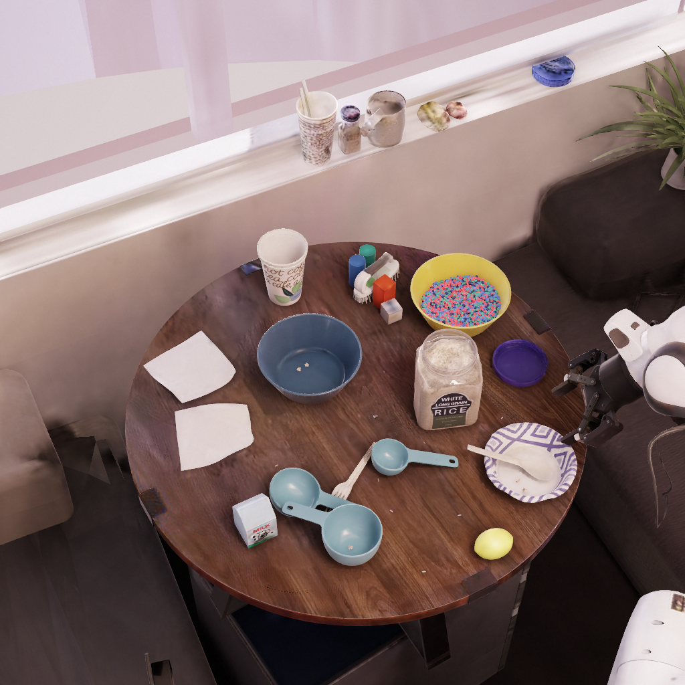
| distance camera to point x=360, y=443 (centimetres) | 197 |
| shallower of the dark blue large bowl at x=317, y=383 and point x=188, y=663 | dark blue large bowl at x=317, y=383 |
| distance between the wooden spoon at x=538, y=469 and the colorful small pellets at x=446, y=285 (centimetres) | 40 |
